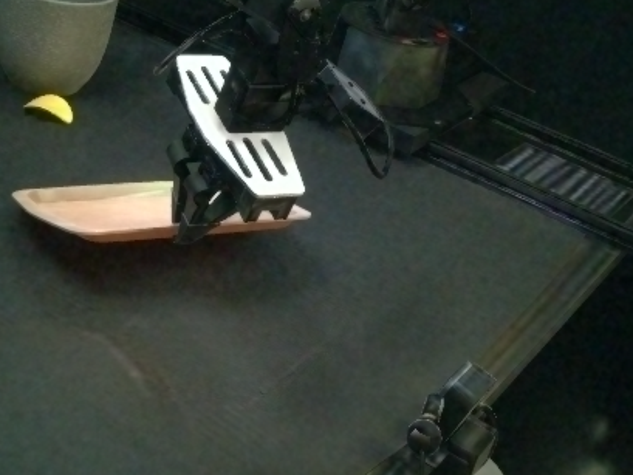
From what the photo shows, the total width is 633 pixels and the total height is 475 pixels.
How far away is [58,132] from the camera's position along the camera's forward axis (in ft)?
3.726

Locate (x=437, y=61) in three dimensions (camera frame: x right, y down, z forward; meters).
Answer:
(0.131, -0.191, 1.287)

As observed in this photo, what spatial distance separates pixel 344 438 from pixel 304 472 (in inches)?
2.07

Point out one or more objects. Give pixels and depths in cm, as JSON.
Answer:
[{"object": "grey pot", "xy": [70, 34], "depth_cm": 114.5}, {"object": "chip", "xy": [61, 107], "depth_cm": 116.4}, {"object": "shallow rectangular dish", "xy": [110, 223], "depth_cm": 94.1}]

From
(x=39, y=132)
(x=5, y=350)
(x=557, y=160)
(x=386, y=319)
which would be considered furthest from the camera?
(x=557, y=160)

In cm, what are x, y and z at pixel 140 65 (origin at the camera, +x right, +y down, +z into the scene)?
(-19.8, -19.3, 132.5)

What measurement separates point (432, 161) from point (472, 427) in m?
0.471

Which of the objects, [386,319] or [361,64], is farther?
[361,64]

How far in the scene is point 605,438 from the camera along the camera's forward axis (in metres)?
1.548

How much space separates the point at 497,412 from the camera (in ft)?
5.500

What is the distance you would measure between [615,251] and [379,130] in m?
0.271

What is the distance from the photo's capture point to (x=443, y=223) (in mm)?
1165

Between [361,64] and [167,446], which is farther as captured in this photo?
[361,64]

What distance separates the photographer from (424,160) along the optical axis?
50.78 inches

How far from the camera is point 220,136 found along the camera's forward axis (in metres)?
0.831

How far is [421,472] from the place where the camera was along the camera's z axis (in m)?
0.801

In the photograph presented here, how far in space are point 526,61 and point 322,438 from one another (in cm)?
80.9

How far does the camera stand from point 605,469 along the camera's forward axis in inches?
61.81
